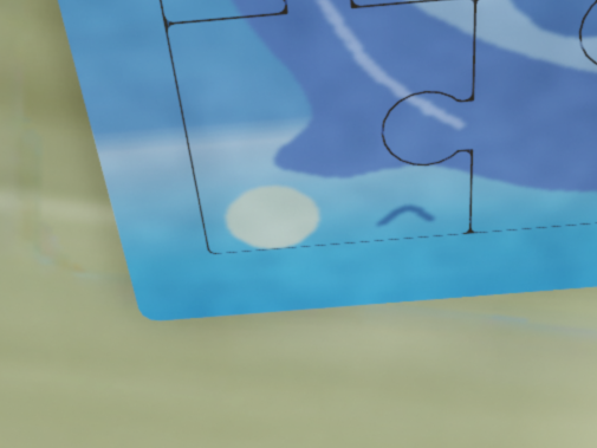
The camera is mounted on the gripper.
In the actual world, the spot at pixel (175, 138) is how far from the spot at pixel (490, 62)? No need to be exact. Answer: 4 centimetres
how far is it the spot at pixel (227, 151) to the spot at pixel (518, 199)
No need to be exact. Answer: 4 centimetres
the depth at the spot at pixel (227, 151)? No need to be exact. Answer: 14 centimetres
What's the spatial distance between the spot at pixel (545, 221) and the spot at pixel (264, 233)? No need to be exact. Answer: 4 centimetres
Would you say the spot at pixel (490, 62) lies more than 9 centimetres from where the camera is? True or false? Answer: true
